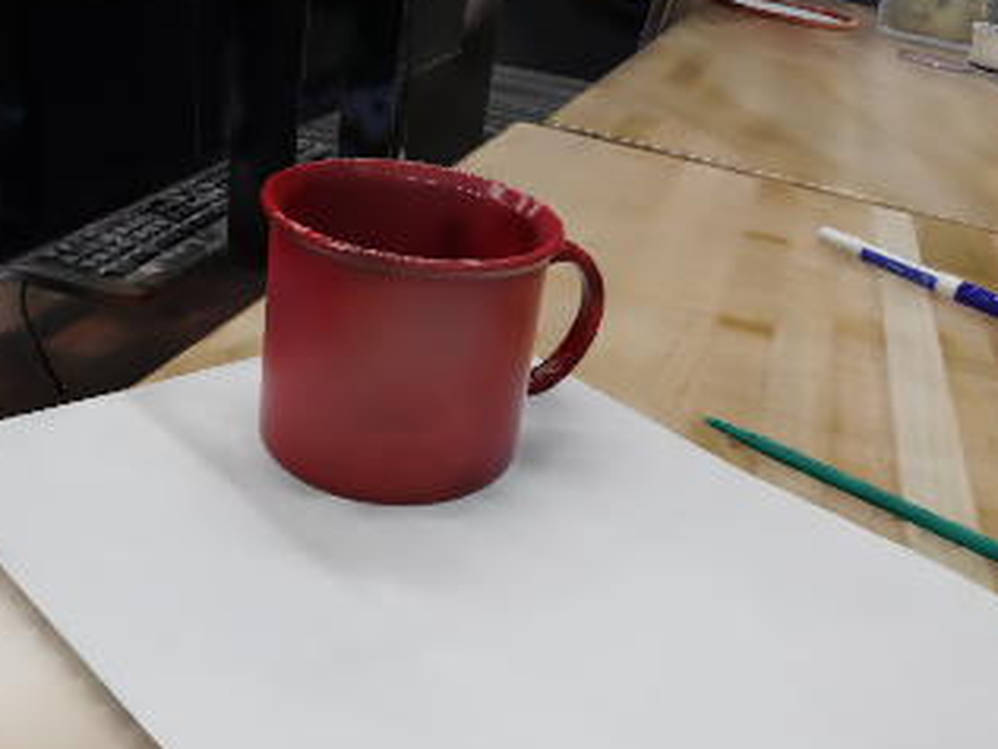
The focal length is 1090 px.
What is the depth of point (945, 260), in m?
0.65
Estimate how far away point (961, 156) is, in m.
0.95
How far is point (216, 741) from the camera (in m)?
0.22
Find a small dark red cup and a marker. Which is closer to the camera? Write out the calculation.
Small dark red cup: pixel (456, 317), depth ≈ 29.6 cm
Marker: pixel (939, 282), depth ≈ 58.6 cm
Comparison: 29.6 < 58.6
Closer: small dark red cup
